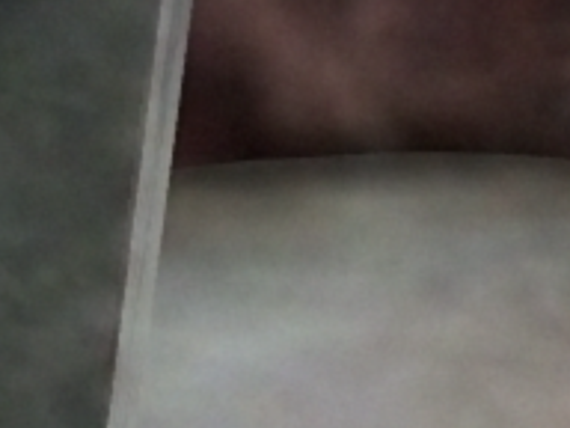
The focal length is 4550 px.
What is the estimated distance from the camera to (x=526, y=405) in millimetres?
438

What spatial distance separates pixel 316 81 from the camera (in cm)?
45.3

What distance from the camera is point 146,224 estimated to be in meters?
0.323

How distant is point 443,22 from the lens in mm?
451

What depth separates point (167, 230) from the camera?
447 millimetres

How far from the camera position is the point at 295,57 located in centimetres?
45.1

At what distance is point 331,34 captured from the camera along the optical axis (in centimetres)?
45.0
